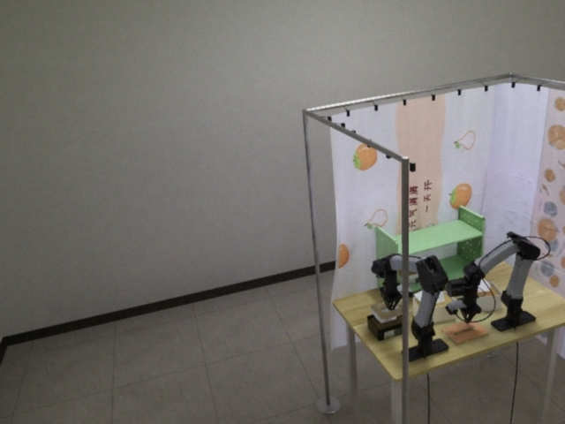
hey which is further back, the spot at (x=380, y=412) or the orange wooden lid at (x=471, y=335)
The spot at (x=380, y=412) is further away.
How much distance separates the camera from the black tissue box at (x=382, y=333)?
That's 2.28 m.
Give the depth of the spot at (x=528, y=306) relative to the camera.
Roughly 2.41 m from the viewpoint.
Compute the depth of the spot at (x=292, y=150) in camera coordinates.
That's 3.86 m.
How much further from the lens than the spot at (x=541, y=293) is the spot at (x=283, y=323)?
The spot at (x=283, y=323) is farther by 1.22 m.
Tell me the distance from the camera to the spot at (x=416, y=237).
Somewhere near 2.58 m.
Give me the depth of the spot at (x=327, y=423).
Roughly 2.83 m.
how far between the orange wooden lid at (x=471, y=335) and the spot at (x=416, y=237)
That's roughly 0.55 m.
